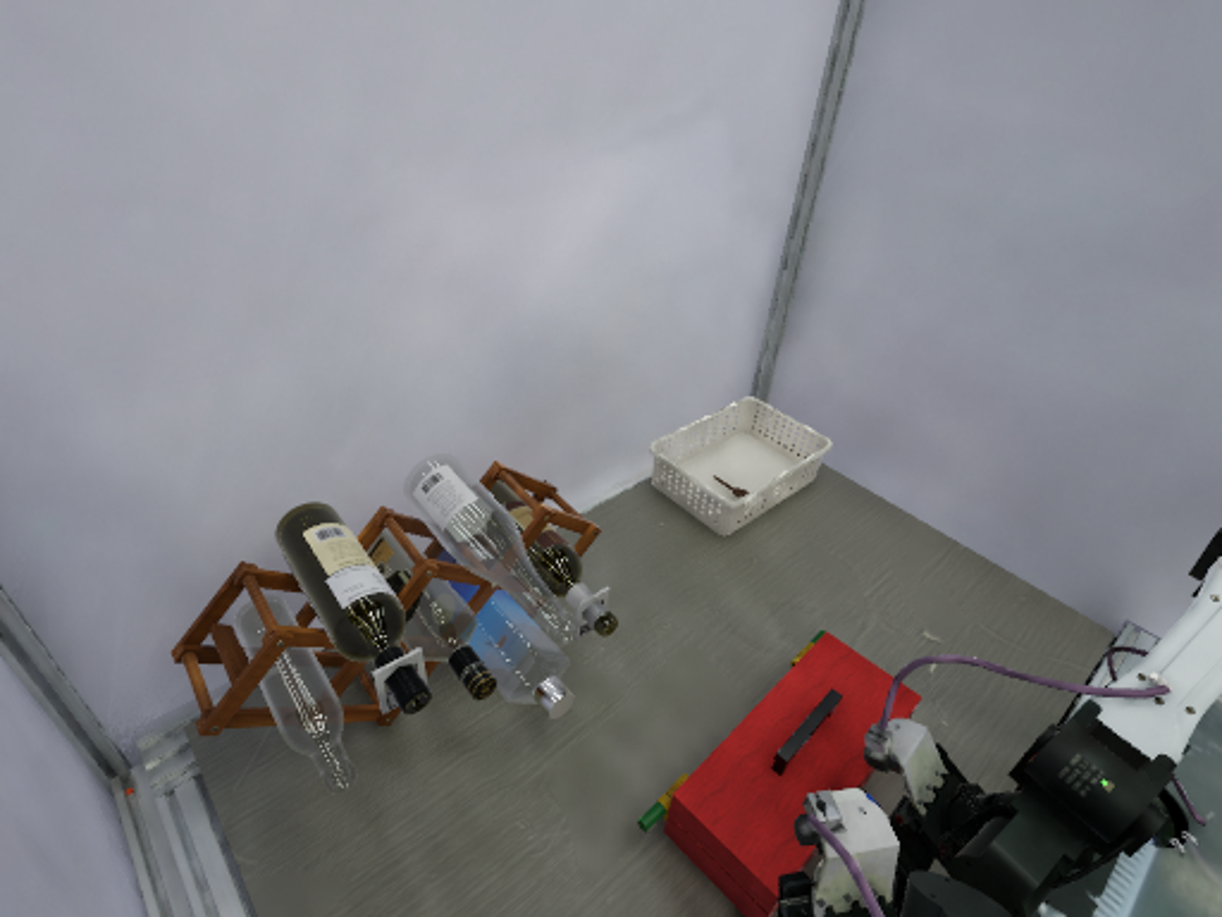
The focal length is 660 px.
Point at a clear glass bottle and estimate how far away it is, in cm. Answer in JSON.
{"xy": [437, 476], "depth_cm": 79.6}
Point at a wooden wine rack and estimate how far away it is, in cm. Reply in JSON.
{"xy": [227, 708], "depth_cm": 64.0}
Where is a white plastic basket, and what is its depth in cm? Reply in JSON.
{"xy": [760, 454], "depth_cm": 132.1}
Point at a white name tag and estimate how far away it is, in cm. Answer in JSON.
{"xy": [390, 703], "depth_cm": 63.9}
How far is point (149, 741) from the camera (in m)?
0.799
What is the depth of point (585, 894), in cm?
68.5
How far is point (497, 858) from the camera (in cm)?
70.7
